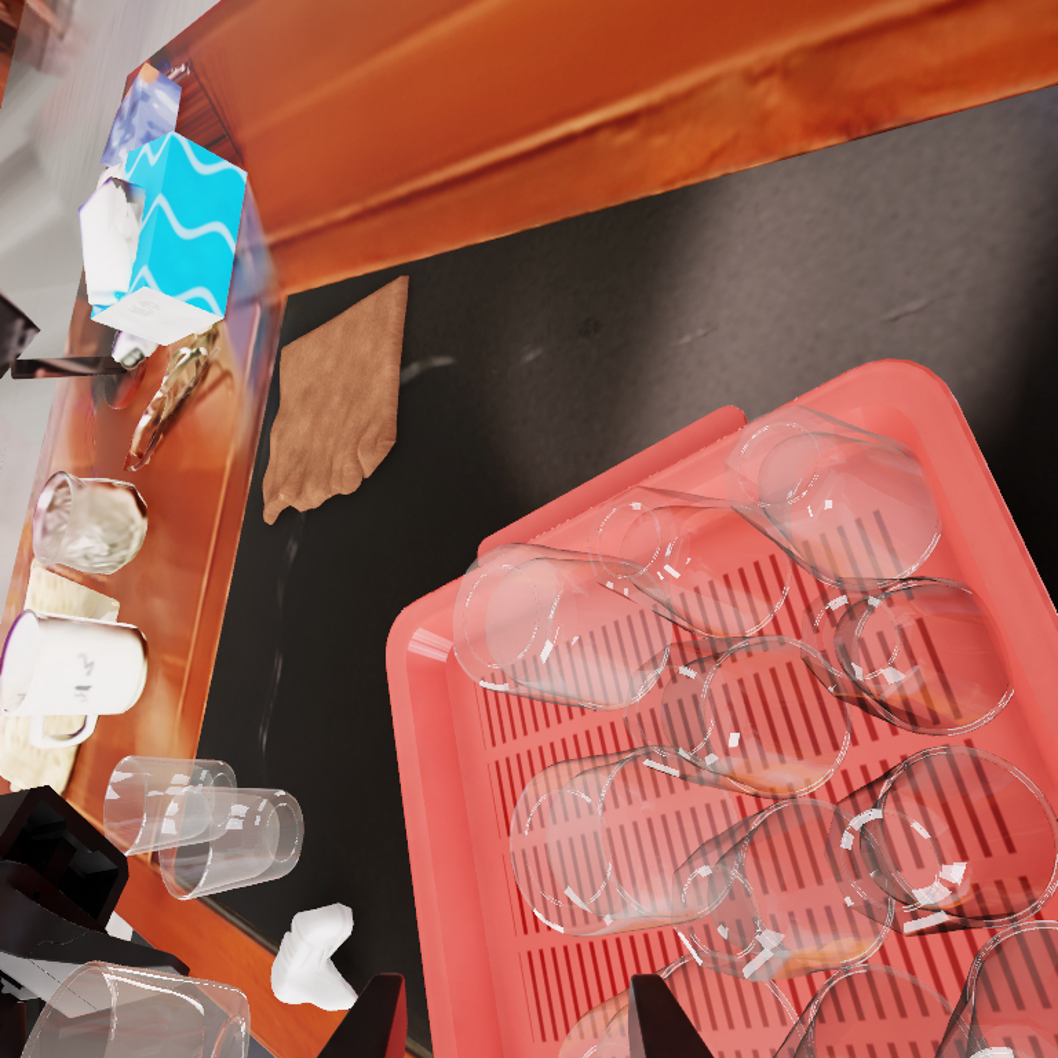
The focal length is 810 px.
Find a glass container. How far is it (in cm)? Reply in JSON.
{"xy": [116, 528], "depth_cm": 62.8}
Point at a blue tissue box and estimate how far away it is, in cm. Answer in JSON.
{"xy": [153, 214], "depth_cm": 60.6}
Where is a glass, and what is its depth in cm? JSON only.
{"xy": [925, 686], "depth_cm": 18.2}
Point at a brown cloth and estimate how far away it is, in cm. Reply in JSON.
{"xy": [310, 440], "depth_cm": 51.6}
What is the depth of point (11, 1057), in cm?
41.3
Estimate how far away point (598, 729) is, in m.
0.295
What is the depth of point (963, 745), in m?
0.217
